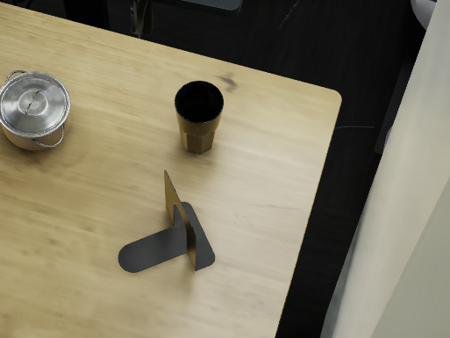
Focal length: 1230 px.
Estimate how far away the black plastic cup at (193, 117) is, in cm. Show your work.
True span ~ 6.8 cm
Opposite edges: (177, 117), (220, 117)
Apparent span = 220 - 177 = 43 px
Distance from the camera = focal length * true span / apparent span = 1230 * 6.8 / 43 = 194.5 cm
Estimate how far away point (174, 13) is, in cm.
295.8
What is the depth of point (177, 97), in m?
1.933
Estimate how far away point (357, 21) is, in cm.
295.9
